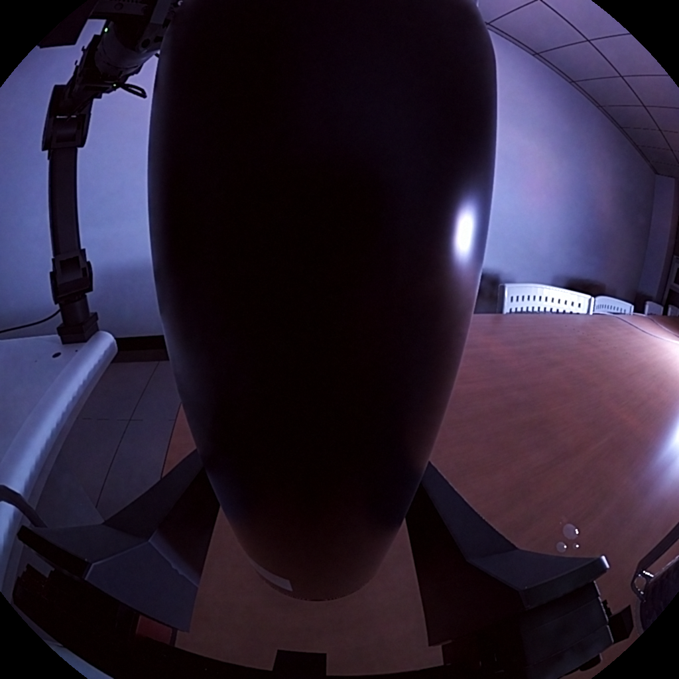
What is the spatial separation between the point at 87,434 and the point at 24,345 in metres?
1.02

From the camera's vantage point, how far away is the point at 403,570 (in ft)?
0.48

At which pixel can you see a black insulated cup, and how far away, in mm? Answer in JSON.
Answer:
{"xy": [359, 156], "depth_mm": 24}

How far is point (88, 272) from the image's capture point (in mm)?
354

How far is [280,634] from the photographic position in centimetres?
10.2

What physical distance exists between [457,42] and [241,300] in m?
0.04

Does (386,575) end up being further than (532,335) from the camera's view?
No

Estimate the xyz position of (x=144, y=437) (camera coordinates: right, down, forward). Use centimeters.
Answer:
(-90.3, 45.7, 108.9)

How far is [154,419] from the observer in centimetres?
120.9

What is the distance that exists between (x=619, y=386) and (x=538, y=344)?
0.630ft

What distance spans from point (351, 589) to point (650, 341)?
1.18 metres

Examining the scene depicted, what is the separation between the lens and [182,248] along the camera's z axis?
0.099ft

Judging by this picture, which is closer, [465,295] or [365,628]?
[465,295]

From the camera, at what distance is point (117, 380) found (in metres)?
1.43

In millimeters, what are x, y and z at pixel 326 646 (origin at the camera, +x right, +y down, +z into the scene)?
(-7, 172, 97)

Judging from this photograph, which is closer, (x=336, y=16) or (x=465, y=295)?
(x=336, y=16)

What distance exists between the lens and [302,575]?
0.07 metres

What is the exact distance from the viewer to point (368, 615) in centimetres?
11.7
